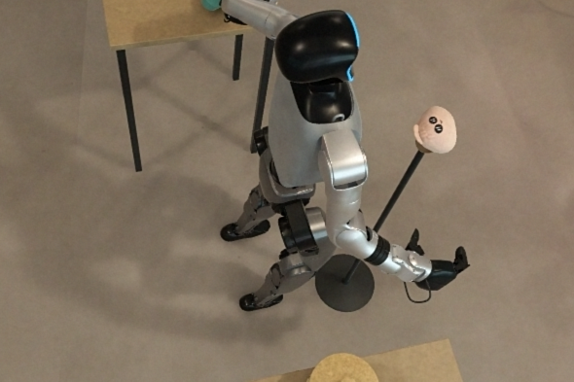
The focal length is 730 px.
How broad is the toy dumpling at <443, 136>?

around 0.09m

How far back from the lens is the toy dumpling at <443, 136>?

around 1.43m

